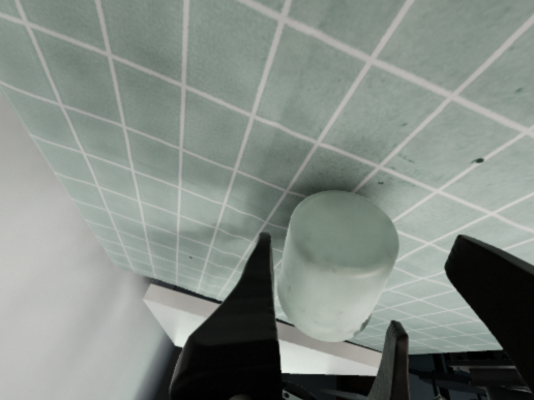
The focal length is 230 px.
Question: Are my fingertips within 20 inches of the point at (40, 243)? Reply YES or NO.
Answer: YES

Question: hmm, the point at (329, 0)... left of my hand or right?
Answer: left

Question: What's the depth of the point at (329, 0) in this frame, in inches? Number only.
Answer: 3

Question: In the camera on the hand, the point at (329, 0) is how much up or down from the gripper center line, in inches? Number only. Positive means down.
Answer: -4

